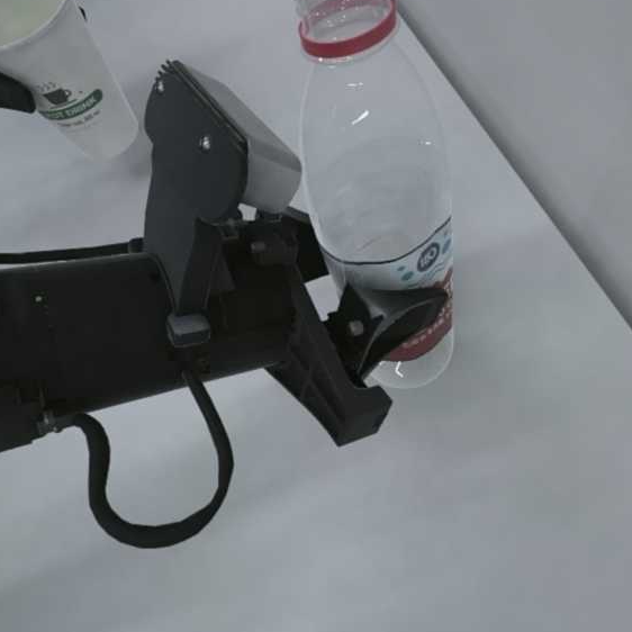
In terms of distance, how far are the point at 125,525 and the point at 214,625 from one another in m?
0.187

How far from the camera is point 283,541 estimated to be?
293 mm

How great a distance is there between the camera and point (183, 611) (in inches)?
11.31

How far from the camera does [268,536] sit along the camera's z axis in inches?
11.64

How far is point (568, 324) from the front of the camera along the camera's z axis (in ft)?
1.029

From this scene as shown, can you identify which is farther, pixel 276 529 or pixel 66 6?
pixel 66 6

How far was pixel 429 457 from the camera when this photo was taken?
0.297 m

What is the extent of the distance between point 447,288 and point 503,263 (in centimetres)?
11.2

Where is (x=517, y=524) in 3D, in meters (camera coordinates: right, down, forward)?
(0.114, 0.118, 0.272)

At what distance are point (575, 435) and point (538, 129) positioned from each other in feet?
0.724

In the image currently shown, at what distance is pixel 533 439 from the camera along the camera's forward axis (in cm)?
28.9

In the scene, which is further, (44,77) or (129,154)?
(129,154)

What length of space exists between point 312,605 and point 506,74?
393 mm

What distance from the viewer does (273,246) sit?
18.4 centimetres

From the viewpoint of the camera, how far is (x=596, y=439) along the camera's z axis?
0.283 meters

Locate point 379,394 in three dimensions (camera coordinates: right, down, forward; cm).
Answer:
(2.3, 2.9, 17.7)

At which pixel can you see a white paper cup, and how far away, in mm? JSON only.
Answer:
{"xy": [45, 36], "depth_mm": 313}

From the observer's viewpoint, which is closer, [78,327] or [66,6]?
[78,327]
